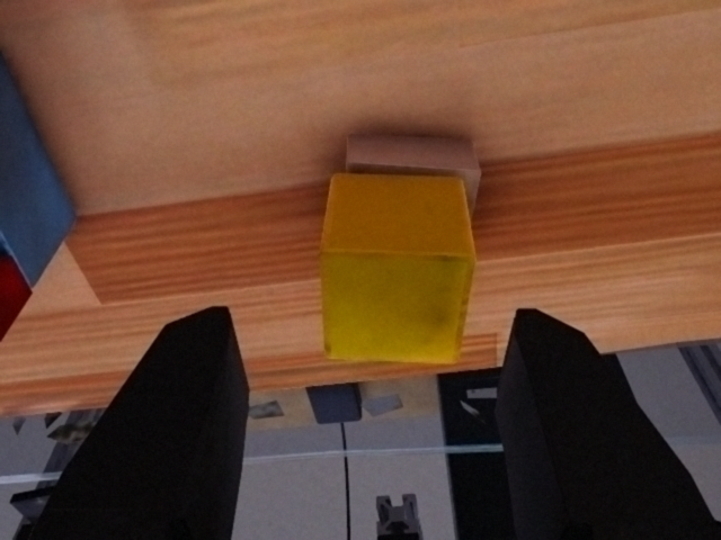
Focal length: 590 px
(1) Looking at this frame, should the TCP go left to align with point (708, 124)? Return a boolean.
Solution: false
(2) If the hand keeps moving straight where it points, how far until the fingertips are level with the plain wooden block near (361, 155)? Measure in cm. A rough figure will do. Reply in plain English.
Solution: For the fingertips to be even with the plain wooden block near (361, 155), the arm must advance 5 cm.
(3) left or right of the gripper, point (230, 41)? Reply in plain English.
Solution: Point (230, 41) lies to the gripper's left.
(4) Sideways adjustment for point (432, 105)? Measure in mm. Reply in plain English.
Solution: The lateral offset of point (432, 105) from the gripper fingertips is 14 mm right.
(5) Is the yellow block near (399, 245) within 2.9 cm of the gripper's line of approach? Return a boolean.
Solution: true
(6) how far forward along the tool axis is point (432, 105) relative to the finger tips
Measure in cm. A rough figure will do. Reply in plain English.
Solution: Only counting the approach direction, point (432, 105) is forward of the fingertip plane by 6 cm.
